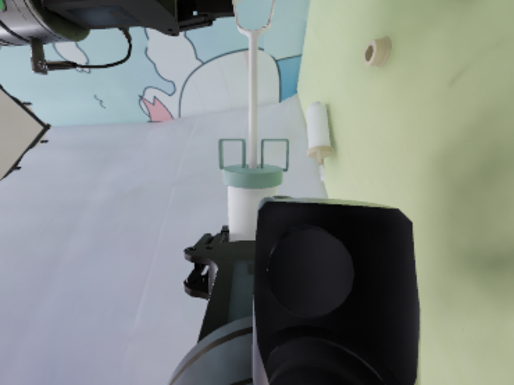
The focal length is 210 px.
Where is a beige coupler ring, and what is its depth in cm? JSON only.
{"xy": [379, 47], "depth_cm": 24.4}
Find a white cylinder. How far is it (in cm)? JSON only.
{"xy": [318, 113], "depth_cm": 43.6}
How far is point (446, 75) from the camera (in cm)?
17.5
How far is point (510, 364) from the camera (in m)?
0.140
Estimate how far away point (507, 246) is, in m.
0.139
